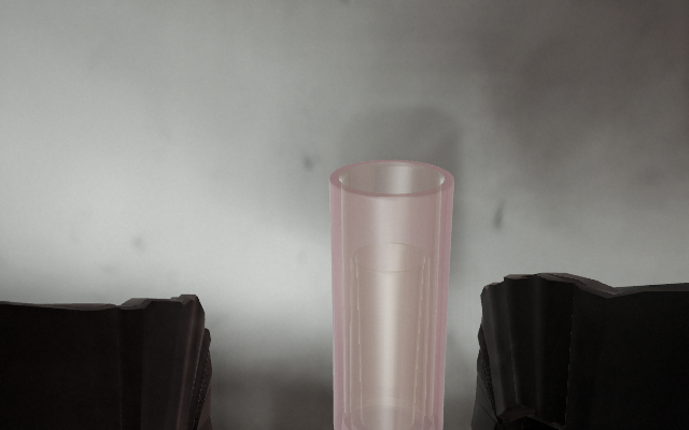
Q: Going 4 centimetres along the direction the fingers point: short of pixel 15,146 still?
A: no
Q: How far are the pincers' tips from pixel 1,239? A rough figure will do. Write numbers in words.
A: five centimetres
Q: Pixel 15,146: lateral and vertical shift needed to align the TCP? A rough figure will do. Write numbers in words.
A: four centimetres left, two centimetres up
Q: Hey, is the hand aimed at pixel 251,268 to within about 3 centimetres?
A: yes
